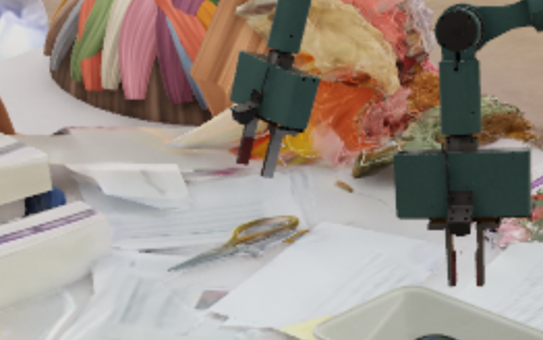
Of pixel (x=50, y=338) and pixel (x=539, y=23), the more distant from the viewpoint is pixel (x=50, y=338).
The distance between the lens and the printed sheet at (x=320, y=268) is eight feet.
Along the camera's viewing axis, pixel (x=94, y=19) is ten feet out.
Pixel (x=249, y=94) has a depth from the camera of eight feet.
